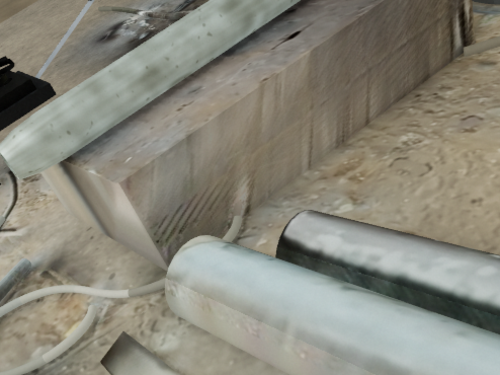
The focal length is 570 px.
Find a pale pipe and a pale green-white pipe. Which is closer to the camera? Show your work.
Pale pipe: pixel (383, 348), depth ≈ 20.4 cm
Pale green-white pipe: pixel (242, 15), depth ≈ 37.7 cm
Depths: 20.4 < 37.7
Closer to the camera: pale pipe
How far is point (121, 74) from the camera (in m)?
0.355
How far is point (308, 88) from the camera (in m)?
0.353
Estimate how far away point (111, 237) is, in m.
0.408
